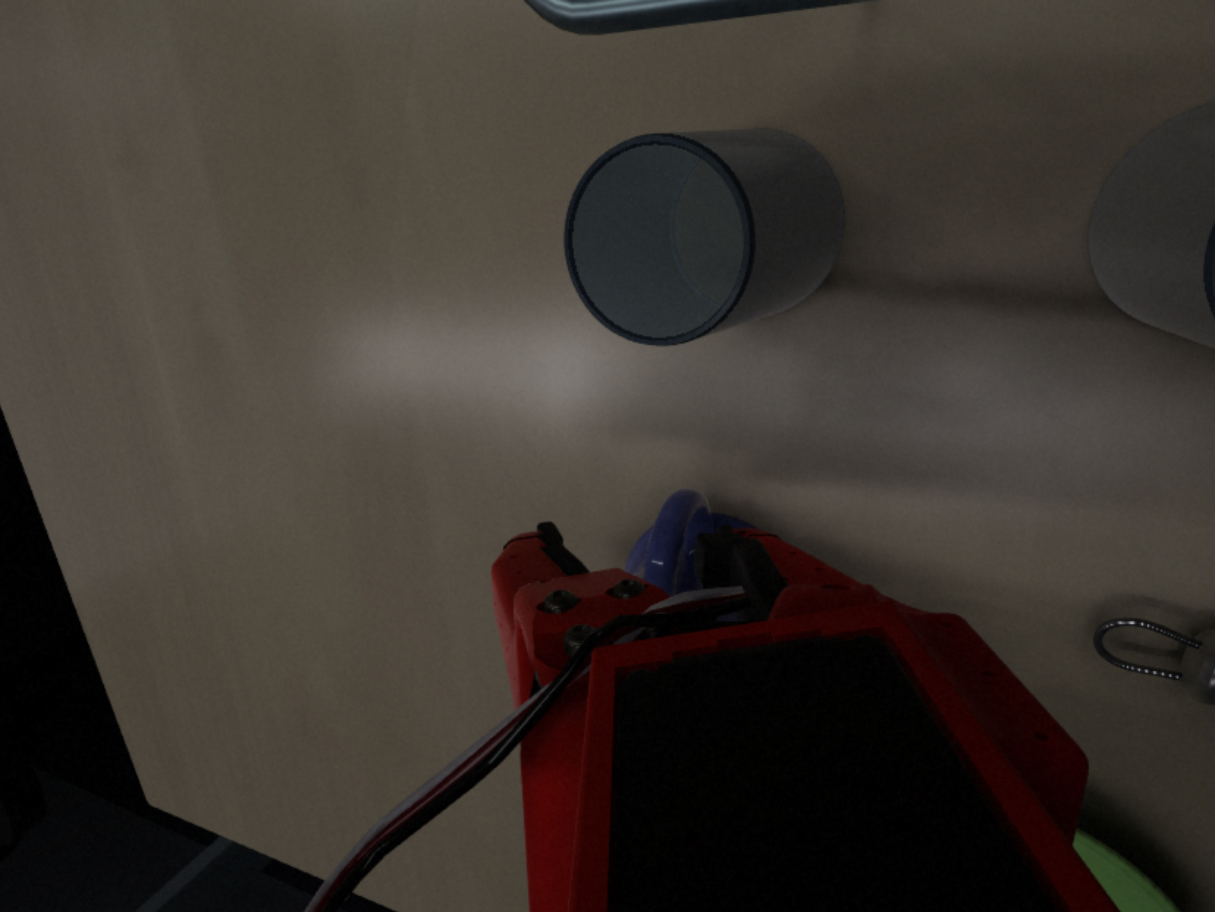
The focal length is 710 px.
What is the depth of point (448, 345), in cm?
23.3
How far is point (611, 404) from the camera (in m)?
0.215
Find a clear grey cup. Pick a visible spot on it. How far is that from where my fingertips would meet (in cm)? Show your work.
Where the fingertips would meet: at (633, 537), depth ≈ 17.9 cm
Clear grey cup: at (665, 270), depth ≈ 12.4 cm
Forward = object depth - fingertip depth = 12.4 - 17.9 = -5.5 cm
Right of the fingertips ≈ 0.5 cm
Down from the fingertips ≈ -5.2 cm
Total distance = √(forward² + right² + down²) = √((-5.5)² + 0.5² + (-5.2)²) = 7.6 cm
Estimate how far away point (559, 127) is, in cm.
19.2
